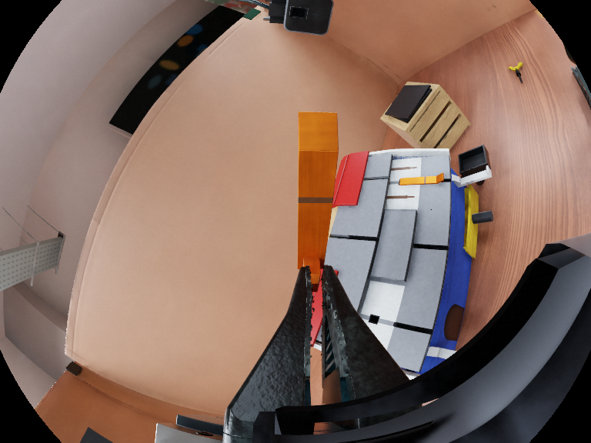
closer to viewer the spot at (316,297) vs the wooden crate at pixel (437,124):
the spot at (316,297)
which nearer the black rectangular slab at pixel (399,108) vs the spot at (314,331):
the spot at (314,331)
line length the spot at (136,260) to the black rectangular slab at pixel (399,108):
0.83 m
the spot at (271,118) depth beyond the spot at (331,251):
0.31 m
distance from camera to the spot at (118,363):
0.46 m
